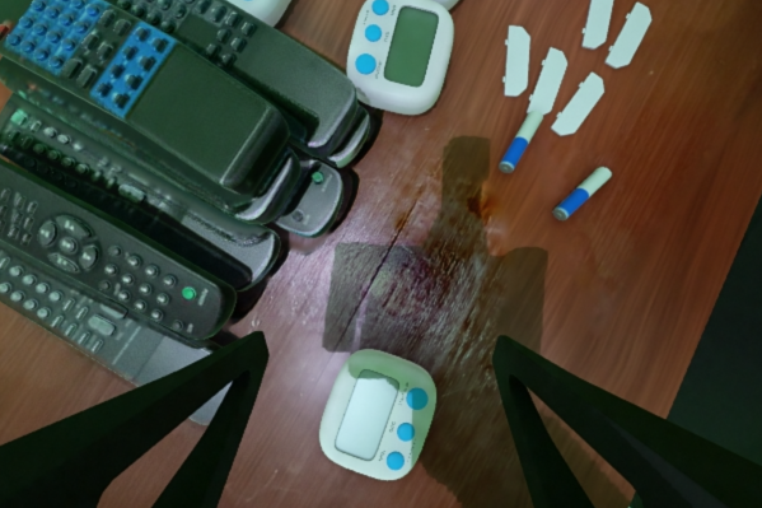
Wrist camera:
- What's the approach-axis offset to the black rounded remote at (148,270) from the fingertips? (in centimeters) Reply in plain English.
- Measured along the approach axis, the fingertips are short of the black rounded remote at (148,270) by 4.6 cm.
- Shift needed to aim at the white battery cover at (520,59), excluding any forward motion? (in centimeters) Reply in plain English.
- The planar move that aligns the end effector with the white battery cover at (520,59) is 9.9 cm right and 12.2 cm up.
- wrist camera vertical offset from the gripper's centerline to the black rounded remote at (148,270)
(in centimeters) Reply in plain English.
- On the wrist cam picture, the black rounded remote at (148,270) is away from where the fingers aim, vertically, by 1.0 cm up.
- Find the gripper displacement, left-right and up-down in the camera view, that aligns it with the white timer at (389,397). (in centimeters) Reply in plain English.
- To line the gripper up with the white timer at (389,397), it should move 0.4 cm right and 7.0 cm down.
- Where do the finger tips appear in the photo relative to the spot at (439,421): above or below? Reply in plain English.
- In the photo, the finger tips are above the spot at (439,421).
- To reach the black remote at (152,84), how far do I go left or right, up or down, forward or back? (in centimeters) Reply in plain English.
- To land the fingertips on the black remote at (152,84), translate the gripper 11.0 cm left, 9.6 cm up and 7.3 cm forward.
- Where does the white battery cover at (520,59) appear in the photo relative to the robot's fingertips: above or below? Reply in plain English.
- The white battery cover at (520,59) appears above the robot's fingertips in the photo.
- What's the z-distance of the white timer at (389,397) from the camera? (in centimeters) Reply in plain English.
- The white timer at (389,397) lies at roughly 16.4 cm from the camera.
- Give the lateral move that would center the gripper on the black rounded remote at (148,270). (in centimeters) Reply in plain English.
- The side-to-side move that centers the gripper on the black rounded remote at (148,270) is 12.8 cm left.
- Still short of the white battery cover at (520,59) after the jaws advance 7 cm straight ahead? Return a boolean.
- True
